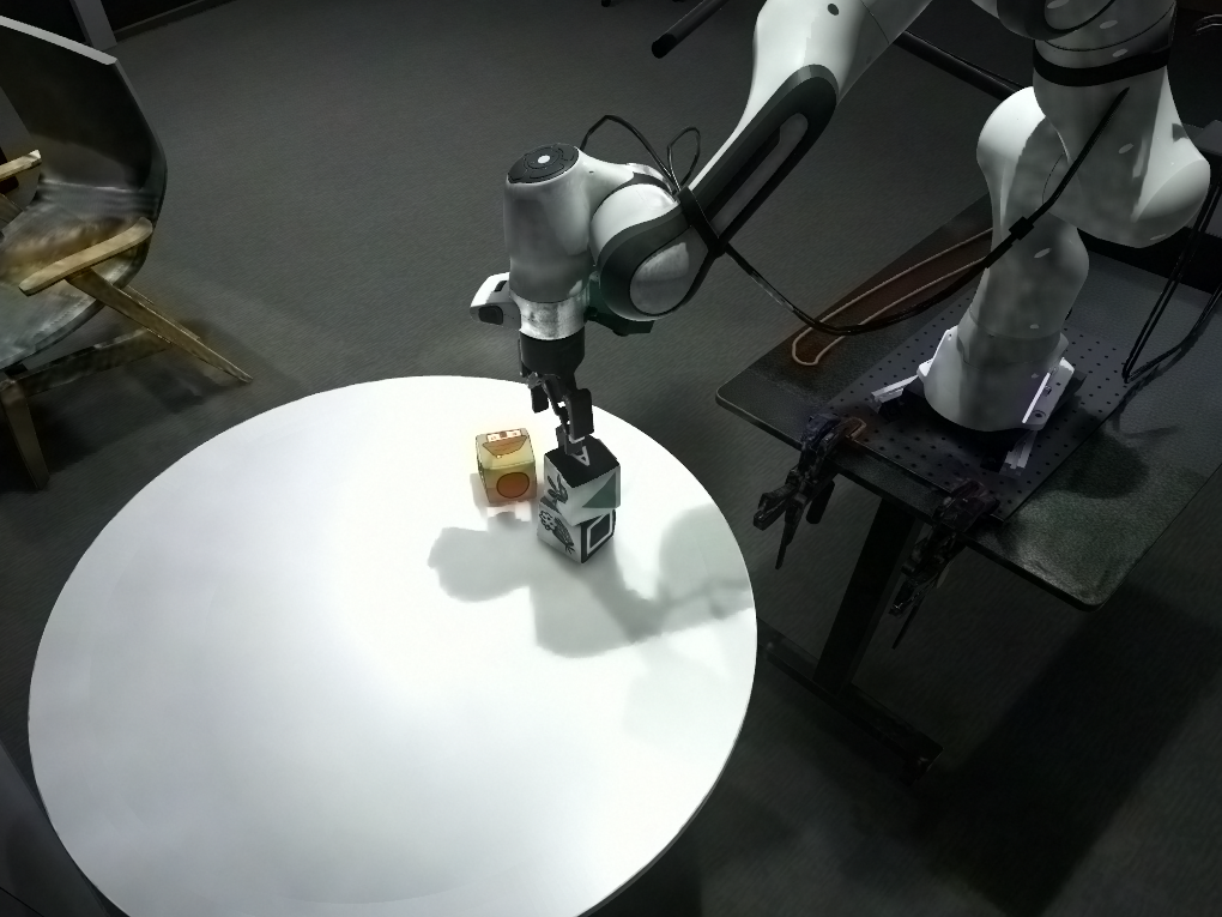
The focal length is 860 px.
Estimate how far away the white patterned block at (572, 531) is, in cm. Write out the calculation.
Actual size ≈ 10.5 cm
Opposite edges: (538, 525), (609, 538)
Apparent size = sqrt((609 - 538)^2 + (538 - 525)^2) = 72 px
Distance = focal length * actual size / apparent size = 860 * 10.5 / 72 = 125.4 cm
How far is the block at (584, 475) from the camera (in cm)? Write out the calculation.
Actual size ≈ 10.4 cm
Opposite edges: (543, 475), (620, 475)
Apparent size = 620 - 543 = 77 px
Distance = focal length * actual size / apparent size = 860 * 10.4 / 77 = 116.2 cm
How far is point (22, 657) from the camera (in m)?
2.145
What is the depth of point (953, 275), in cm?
150.3
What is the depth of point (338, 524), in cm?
131.6
